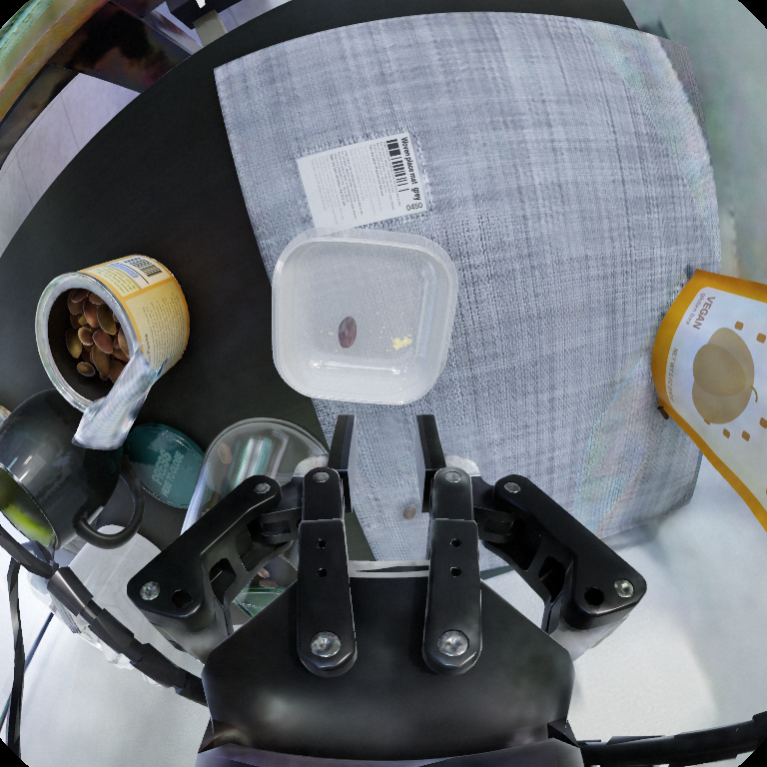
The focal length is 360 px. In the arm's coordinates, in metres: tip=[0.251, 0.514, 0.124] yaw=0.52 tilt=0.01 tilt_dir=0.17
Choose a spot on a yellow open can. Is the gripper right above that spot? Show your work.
Yellow open can: at (156, 351)
Where the gripper would land: (384, 372)
Error right in the picture ≈ -0.124 m
Error up in the picture ≈ 0.029 m
Picture right, in the arm's axes = (cos(yaw), sin(yaw)) = (cos(0.52), sin(0.52)) = (0.868, 0.497)
Picture up, in the arm's axes = (-sin(yaw), cos(yaw)) = (-0.497, 0.868)
Move = error right × picture right + error up × picture up = -0.124 × (0.868, 0.497) + 0.029 × (-0.497, 0.868) = (-0.122, -0.036) m
Goal = tip + move = (0.251, 0.514) + (-0.122, -0.036) = (0.129, 0.478) m
Distance to move = √((-0.122)² + (-0.036)²) = 0.127 m
Lined up (within 0.02 m)? 0.127 ≥ 0.02, so no
